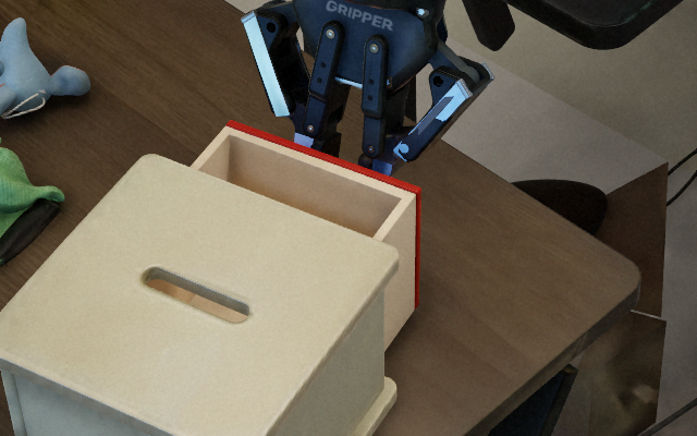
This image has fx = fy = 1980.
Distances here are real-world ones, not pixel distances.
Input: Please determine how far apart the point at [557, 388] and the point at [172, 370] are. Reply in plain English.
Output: Estimated: 0.254 meters.
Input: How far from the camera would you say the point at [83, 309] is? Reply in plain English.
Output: Roughly 0.933 meters.
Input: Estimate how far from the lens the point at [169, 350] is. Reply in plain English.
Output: Roughly 0.914 meters from the viewpoint.
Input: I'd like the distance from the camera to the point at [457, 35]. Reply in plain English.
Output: The depth is 2.300 meters.
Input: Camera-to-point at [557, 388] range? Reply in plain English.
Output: About 1.068 meters from the camera.
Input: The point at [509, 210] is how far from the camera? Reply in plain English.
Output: 1.124 meters.
